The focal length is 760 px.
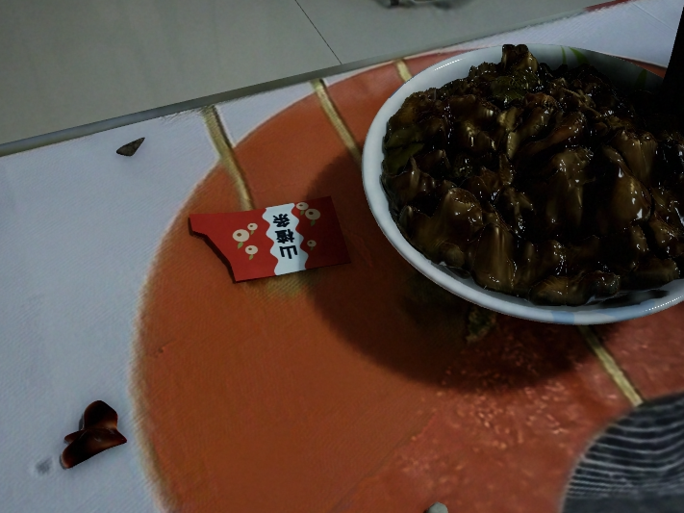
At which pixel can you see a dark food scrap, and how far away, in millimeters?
(101, 433), 333 millimeters

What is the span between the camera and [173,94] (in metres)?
1.315

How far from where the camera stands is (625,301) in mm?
336

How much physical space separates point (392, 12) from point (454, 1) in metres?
0.129

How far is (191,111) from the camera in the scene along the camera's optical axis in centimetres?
47.4

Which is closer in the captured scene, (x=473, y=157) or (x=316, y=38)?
(x=473, y=157)

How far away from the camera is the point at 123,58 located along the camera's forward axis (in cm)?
137.4

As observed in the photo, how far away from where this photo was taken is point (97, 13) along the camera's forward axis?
4.777ft

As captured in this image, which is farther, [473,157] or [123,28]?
[123,28]

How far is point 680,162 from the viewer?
13.72 inches

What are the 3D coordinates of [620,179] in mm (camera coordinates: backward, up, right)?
(-330, 33, 120)

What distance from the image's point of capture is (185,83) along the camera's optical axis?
133.4 centimetres

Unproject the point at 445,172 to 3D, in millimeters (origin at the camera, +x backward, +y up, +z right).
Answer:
(-363, 40, 49)

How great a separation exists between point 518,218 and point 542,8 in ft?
4.204

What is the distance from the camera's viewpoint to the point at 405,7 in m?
1.491

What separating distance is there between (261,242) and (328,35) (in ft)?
3.612

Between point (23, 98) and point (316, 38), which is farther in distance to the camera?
point (316, 38)

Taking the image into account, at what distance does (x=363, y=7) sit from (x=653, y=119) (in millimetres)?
1188

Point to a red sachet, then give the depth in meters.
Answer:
(287, 229), 0.413 meters
